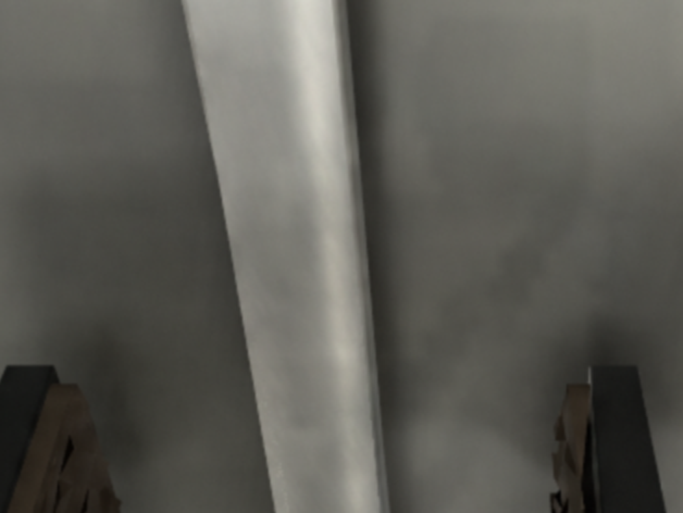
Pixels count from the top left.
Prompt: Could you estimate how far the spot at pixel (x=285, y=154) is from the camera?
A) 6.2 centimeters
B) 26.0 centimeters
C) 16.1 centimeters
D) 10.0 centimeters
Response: D) 10.0 centimeters

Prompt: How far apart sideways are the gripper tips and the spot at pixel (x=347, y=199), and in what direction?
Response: 0.3 centimeters right

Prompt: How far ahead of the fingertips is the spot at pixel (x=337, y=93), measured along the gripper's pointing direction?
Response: 0.6 centimeters

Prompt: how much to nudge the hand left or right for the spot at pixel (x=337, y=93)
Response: 0.3 centimeters right

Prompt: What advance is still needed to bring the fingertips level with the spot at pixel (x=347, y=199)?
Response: 0.5 centimeters

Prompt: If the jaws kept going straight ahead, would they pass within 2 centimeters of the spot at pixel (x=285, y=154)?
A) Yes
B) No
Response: B) No

